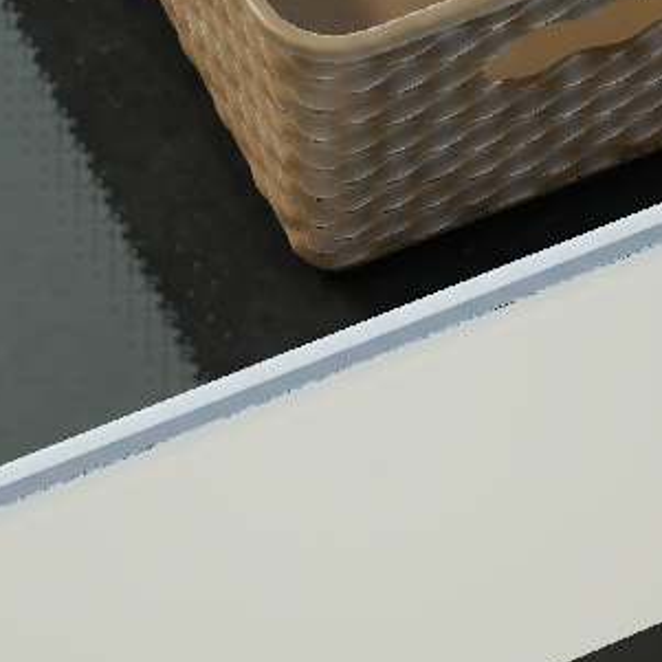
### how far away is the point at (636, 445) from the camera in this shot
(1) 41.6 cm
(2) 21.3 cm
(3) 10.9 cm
1

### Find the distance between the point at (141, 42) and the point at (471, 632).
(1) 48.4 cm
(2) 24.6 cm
1

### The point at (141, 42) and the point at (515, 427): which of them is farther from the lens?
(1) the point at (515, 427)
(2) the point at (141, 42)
2

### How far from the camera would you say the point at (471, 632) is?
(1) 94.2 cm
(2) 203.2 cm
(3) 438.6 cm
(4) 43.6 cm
4

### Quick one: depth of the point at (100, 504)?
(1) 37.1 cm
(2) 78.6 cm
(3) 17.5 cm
1

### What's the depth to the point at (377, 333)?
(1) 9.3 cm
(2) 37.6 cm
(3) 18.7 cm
2

